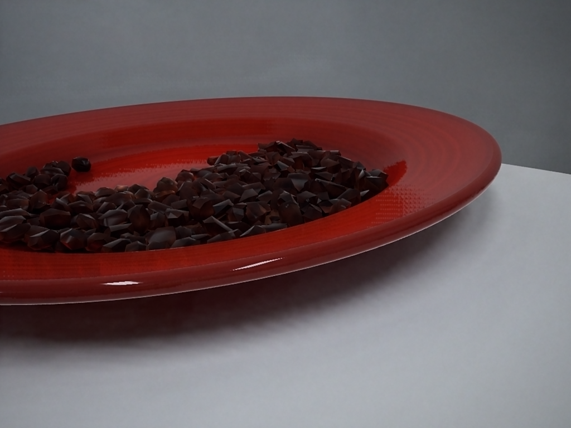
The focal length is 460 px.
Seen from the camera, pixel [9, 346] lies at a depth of 11cm.
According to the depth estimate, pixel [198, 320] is 12cm from the camera.
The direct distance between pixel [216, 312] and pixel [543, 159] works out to 56cm.
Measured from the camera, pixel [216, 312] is 12cm away.
